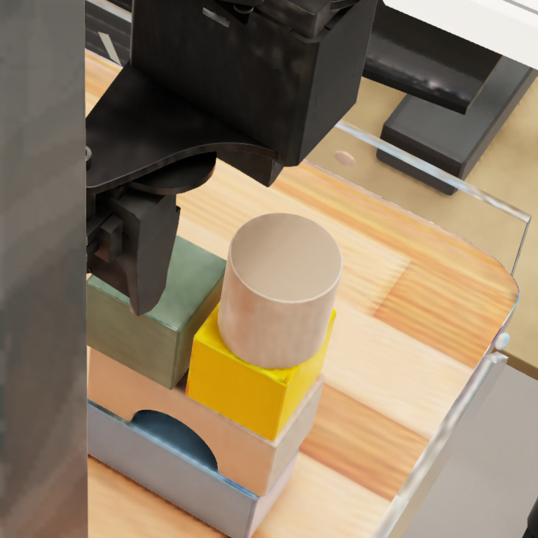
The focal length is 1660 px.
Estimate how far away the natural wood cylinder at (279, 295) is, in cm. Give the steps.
True size ~ 4.1 cm
Opposite edges: (267, 368), (293, 214)
Apparent size = sqrt((293 - 267)**2 + (368 - 214)**2) = 156 px
Distance from the camera = focal length * true size / apparent size = 1660 * 4.1 / 156 = 43.6 cm
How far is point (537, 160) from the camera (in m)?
1.117
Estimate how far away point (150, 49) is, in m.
0.374
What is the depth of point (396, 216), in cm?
58.7
